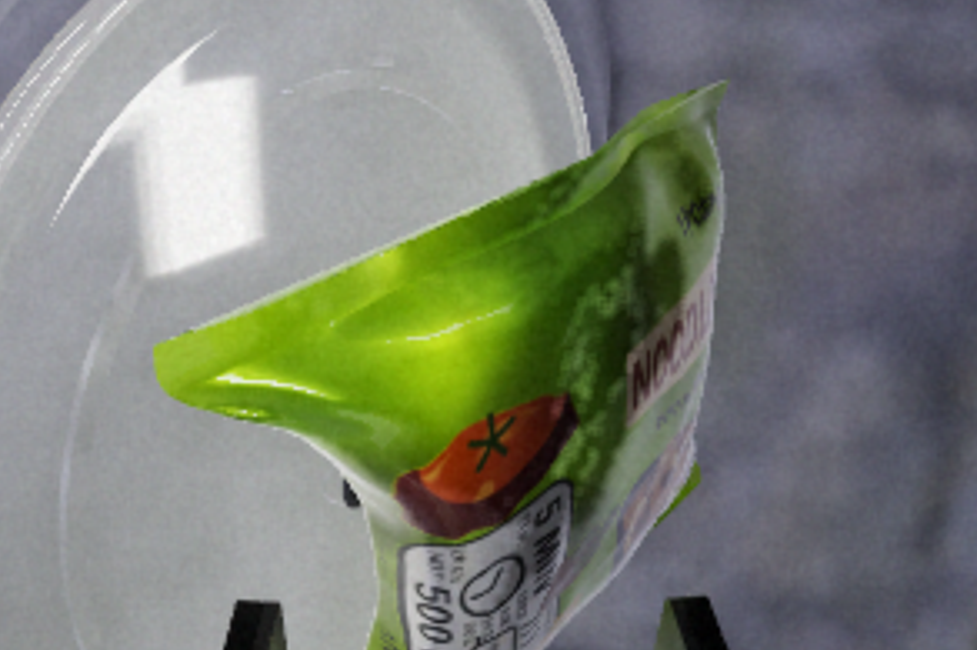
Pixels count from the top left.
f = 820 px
[request] Please tell me the depth of point 495,608 as seen from the camera. Use inches. Just the number.
[reply] 5.9
[request] What left-right shift would put the TCP in line with point 495,608? Use inches.
[reply] right 0.2
